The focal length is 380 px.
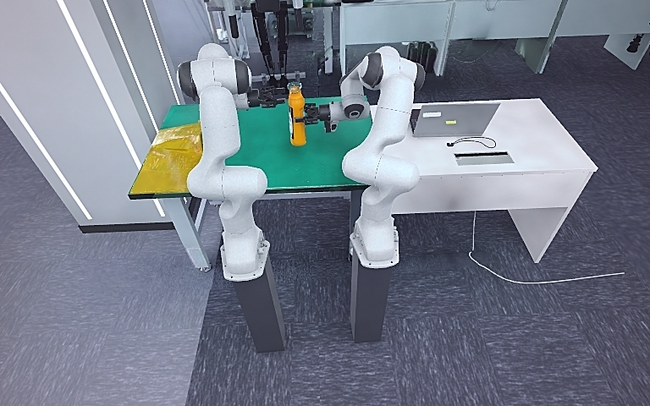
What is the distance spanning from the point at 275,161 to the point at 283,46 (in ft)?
5.666

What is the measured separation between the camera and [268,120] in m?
2.153

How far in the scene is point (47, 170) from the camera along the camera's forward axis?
2.216m

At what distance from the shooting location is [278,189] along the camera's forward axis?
5.766ft

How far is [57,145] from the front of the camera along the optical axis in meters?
2.098

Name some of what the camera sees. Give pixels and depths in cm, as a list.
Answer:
- laptop (479, 116): 184.7 cm
- orange bottle (296, 139): 176.6 cm

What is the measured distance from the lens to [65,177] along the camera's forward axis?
225.5 cm

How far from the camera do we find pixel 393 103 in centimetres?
116.3

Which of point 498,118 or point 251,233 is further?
point 498,118

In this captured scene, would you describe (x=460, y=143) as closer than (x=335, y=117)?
No

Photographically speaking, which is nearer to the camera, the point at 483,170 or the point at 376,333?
the point at 483,170

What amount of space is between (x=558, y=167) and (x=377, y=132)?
1.115m

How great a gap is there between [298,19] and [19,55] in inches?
78.11

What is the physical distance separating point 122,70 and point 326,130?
1027mm

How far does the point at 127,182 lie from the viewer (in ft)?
7.536

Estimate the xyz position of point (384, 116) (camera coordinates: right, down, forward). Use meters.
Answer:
(0.184, -0.268, 1.178)

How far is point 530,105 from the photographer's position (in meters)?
2.191

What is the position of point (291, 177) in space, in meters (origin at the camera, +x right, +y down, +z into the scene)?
(-0.158, -0.122, 1.801)
